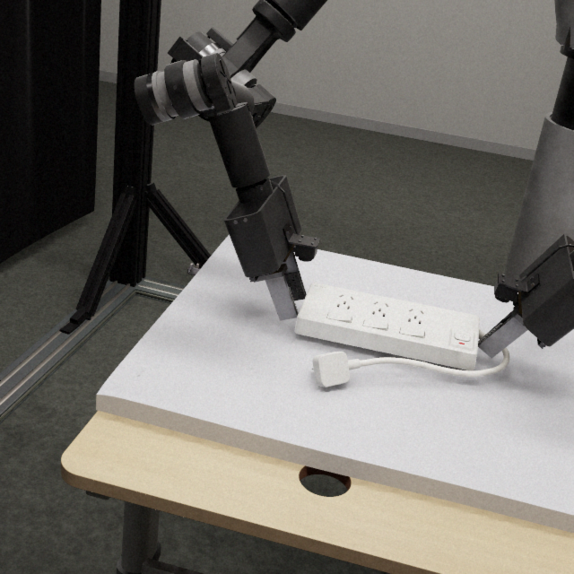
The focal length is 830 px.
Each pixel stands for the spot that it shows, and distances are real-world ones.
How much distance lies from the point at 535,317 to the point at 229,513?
0.390 meters

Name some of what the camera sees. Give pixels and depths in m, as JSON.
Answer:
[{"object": "white power strip", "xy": [377, 317], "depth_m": 1.012}, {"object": "white power cord", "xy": [327, 374], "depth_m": 0.913}]

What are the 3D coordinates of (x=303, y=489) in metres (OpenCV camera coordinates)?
(0.016, 0.194, 0.796)

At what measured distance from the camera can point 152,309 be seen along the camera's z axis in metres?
2.358

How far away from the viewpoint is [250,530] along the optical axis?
75.1 cm

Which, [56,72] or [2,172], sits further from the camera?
[56,72]

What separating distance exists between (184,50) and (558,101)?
0.612 meters

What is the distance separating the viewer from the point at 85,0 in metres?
2.452

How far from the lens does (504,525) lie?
786 millimetres

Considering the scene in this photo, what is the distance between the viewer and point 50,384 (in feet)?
6.464

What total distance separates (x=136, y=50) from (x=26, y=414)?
0.956 m

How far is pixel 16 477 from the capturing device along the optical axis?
166.7cm

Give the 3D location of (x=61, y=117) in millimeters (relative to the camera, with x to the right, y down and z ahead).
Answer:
(-680, -512, 2504)

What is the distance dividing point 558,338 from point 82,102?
2013 millimetres

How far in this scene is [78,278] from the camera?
8.115 feet

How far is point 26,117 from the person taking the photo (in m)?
2.333

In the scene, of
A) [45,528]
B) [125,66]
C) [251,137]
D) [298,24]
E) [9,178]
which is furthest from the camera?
[9,178]

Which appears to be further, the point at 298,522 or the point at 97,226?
the point at 97,226
